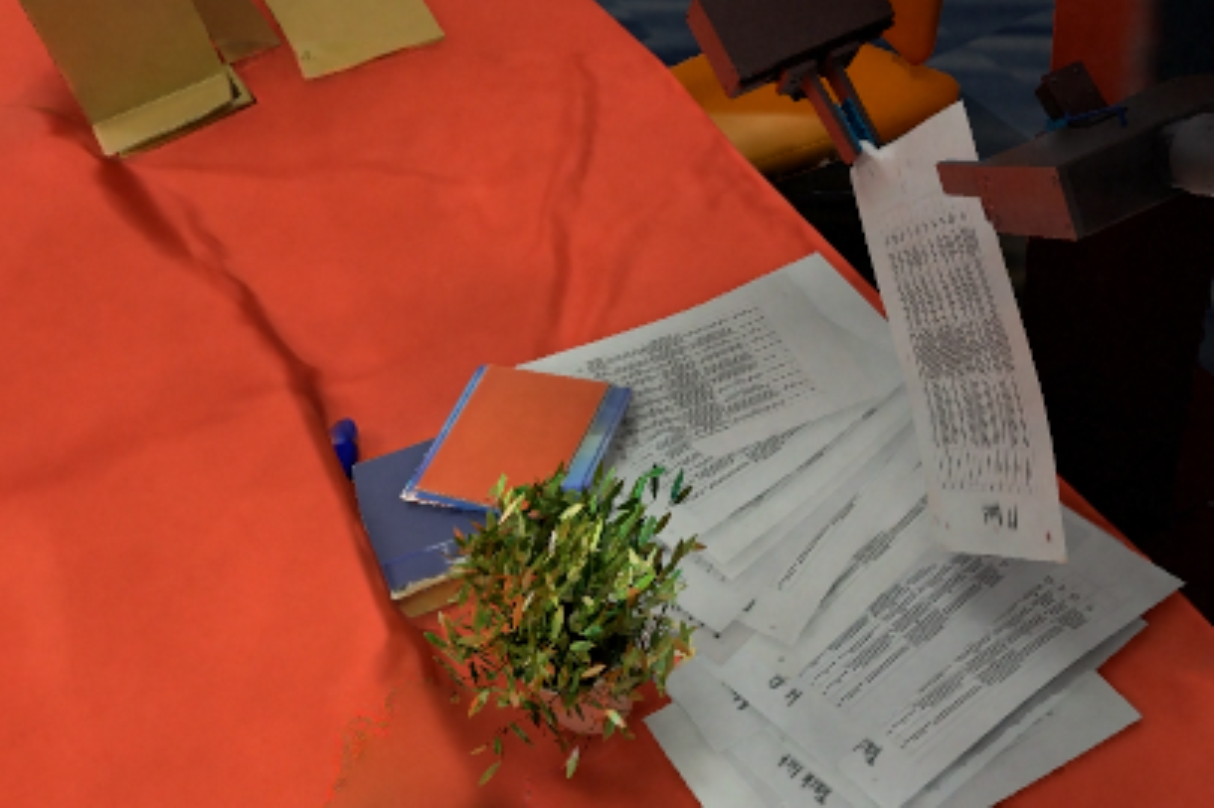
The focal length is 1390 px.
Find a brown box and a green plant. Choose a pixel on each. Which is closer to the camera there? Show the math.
Brown box: at (123, 7), depth ≈ 203.7 cm
Green plant: at (589, 672), depth ≈ 104.7 cm
Compare the depths: 104.7 < 203.7
Closer: green plant
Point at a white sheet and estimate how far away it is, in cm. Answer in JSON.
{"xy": [818, 290], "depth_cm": 150.6}
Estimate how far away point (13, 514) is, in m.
1.561
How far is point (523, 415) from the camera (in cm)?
142.4
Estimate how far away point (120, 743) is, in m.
1.293
